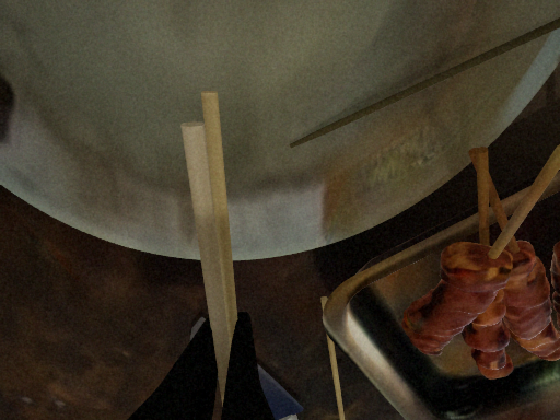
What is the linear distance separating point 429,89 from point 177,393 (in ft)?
0.540

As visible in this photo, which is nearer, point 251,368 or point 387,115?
point 251,368

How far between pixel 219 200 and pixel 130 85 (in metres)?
0.119

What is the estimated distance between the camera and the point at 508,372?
262 mm

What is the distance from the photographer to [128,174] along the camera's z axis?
19.3 cm

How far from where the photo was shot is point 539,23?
0.142m

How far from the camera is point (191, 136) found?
0.075 metres

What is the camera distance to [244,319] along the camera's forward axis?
10.6 centimetres

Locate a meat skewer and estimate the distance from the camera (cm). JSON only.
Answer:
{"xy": [443, 307], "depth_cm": 19.9}

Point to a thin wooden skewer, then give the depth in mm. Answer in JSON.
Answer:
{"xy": [194, 146], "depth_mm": 76}

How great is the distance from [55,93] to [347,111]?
0.147 m

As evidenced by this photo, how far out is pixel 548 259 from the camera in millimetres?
227

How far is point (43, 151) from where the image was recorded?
181 millimetres

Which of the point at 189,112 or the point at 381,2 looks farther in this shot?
the point at 189,112

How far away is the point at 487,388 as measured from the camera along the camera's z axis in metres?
0.288

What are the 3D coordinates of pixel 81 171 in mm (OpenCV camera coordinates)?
(-110, -22, 189)

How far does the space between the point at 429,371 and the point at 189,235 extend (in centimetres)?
23.2

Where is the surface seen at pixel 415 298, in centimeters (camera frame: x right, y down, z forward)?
(9.8, 6.4, 24.6)

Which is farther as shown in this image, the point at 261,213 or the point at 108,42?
the point at 261,213
